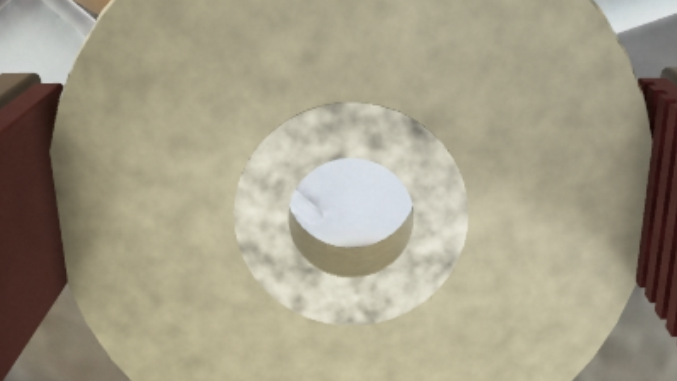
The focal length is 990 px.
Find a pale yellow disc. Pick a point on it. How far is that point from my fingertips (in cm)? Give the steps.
Where the fingertips would meet: pixel (350, 158), depth ~ 12.1 cm
Pale yellow disc: pixel (538, 121), depth ~ 10.5 cm
Ahead = object depth - fingertip depth = 10.5 - 12.1 = -1.6 cm
Right of the fingertips ~ 2.0 cm
Down from the fingertips ~ -0.1 cm
Total distance = sqrt(ahead**2 + right**2 + down**2) = sqrt((-1.6)**2 + 2.0**2 + (-0.1)**2) = 2.6 cm
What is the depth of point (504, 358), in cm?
11.7
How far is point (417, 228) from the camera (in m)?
0.11
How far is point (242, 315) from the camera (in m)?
0.12
